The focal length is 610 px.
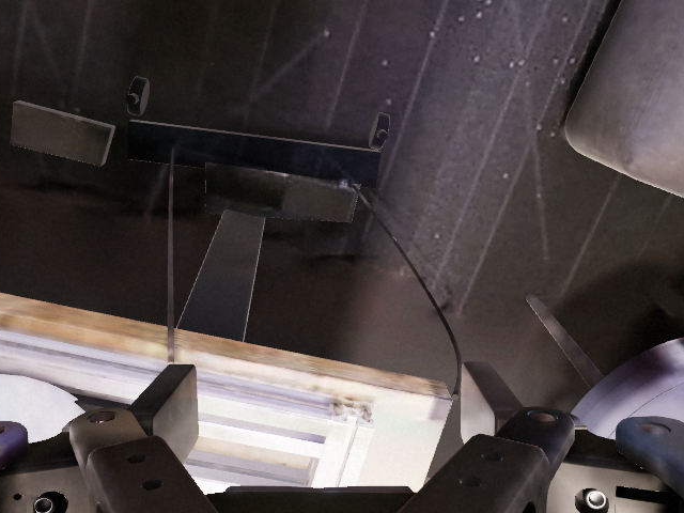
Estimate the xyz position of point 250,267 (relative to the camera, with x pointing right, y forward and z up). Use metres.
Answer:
(-0.139, 0.933, -0.017)

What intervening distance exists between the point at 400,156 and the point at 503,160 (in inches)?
8.72

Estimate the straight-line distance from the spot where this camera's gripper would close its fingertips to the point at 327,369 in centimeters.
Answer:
33.2

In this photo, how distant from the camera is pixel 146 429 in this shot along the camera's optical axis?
126 mm

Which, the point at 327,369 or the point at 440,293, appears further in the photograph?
the point at 440,293

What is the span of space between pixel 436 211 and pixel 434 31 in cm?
36.5

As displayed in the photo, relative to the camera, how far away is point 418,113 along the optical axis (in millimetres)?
1249

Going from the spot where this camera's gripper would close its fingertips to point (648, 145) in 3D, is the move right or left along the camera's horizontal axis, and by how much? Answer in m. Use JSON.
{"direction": "right", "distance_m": 0.469}

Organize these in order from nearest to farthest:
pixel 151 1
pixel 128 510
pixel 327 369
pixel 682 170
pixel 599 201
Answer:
pixel 128 510, pixel 327 369, pixel 682 170, pixel 151 1, pixel 599 201

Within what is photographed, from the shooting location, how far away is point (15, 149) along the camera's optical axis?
1.223 meters

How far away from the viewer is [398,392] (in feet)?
1.636

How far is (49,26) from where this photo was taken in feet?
3.765

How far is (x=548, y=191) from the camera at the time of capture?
132.6cm

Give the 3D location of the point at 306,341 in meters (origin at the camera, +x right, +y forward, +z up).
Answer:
(-0.083, 1.419, -0.197)

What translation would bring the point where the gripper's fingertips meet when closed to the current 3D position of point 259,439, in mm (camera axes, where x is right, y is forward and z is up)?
(-59, 291, -101)

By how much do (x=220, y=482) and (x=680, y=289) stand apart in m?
1.308

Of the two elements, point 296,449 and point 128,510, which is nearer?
point 128,510

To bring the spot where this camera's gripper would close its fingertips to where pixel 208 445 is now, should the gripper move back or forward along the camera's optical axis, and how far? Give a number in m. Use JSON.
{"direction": "forward", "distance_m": 0.330}

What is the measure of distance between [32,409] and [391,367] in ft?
3.637

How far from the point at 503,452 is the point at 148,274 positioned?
132.0 cm

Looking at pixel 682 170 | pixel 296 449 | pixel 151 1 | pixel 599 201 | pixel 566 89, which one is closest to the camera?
pixel 296 449

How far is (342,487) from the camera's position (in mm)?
97

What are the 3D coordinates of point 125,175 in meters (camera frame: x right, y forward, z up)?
(-0.443, 1.256, 0.165)

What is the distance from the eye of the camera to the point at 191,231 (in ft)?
4.288

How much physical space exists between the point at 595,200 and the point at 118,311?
1.081 meters

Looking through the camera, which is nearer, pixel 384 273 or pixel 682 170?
pixel 682 170

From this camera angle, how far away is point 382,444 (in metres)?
0.515
